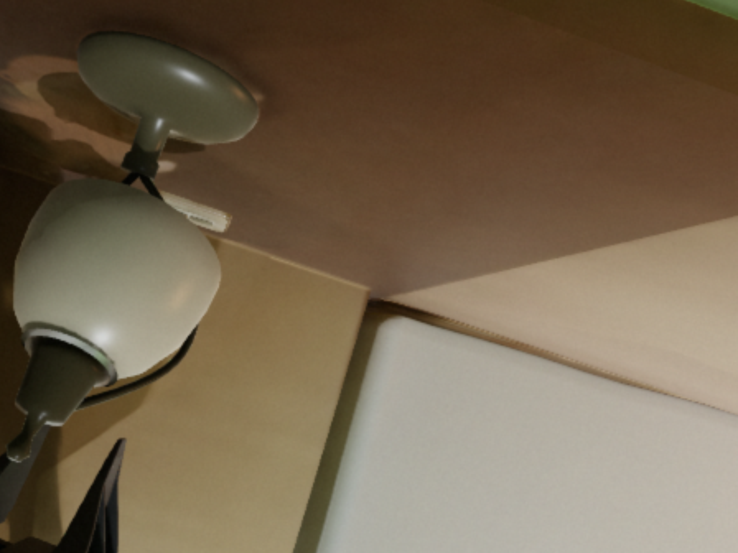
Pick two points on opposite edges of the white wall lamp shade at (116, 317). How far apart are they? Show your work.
Actual size ≈ 9.5 cm
Edges: (15, 314), (199, 321)
Size in pixels = √((199 − 15)² + (321 − 314)²) = 184 px
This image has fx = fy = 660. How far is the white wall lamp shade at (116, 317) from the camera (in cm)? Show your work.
Depth = focal length × actual size / size in pixels = 660 × 9.5 / 184 = 34.1 cm
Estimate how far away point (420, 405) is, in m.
0.812
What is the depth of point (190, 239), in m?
0.349
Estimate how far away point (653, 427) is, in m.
0.848
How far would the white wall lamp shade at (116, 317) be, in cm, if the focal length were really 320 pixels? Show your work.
Depth = focal length × actual size / size in pixels = 320 × 9.5 / 184 = 16.5 cm
